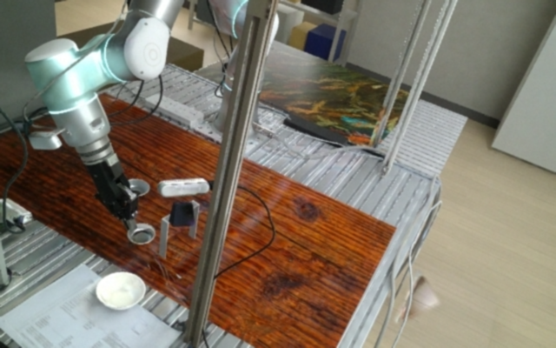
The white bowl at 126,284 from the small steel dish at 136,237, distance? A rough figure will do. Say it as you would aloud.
Thirteen centimetres

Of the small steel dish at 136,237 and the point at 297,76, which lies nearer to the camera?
The small steel dish at 136,237

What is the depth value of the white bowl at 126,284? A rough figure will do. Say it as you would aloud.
One hundred eight centimetres

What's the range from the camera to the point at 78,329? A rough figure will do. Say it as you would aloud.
Ninety-eight centimetres

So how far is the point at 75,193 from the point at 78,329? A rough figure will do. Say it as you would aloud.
Forty-four centimetres

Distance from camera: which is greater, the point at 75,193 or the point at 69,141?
The point at 75,193

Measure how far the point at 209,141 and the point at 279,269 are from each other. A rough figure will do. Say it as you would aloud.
Fifty-nine centimetres

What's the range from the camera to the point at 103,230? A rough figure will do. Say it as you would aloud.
One hundred twenty-two centimetres

